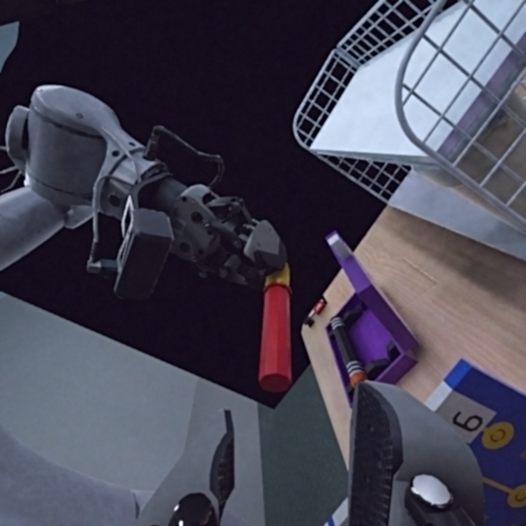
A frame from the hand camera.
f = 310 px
Operator: Estimate the red cylindrical stick at (280, 329)'s real width, not how big it looks in the image.
Robot: ~0.9 inches
Operator: How far is the purple case from where the picture was taken?
Robot: ~19.6 inches
